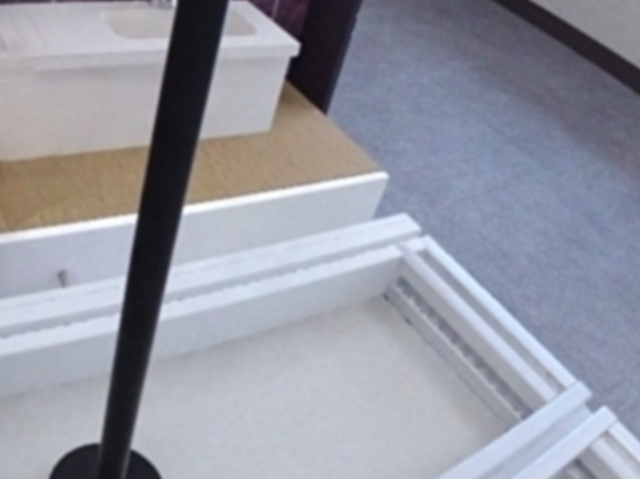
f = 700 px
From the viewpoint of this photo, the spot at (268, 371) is 43.9 cm away.
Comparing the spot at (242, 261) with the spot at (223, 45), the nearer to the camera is the spot at (242, 261).
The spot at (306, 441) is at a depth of 40.5 cm.
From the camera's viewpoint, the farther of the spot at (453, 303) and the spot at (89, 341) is the spot at (453, 303).
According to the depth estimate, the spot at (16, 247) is 56.1 cm from the camera.
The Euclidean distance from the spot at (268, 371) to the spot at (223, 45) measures 38.1 cm.
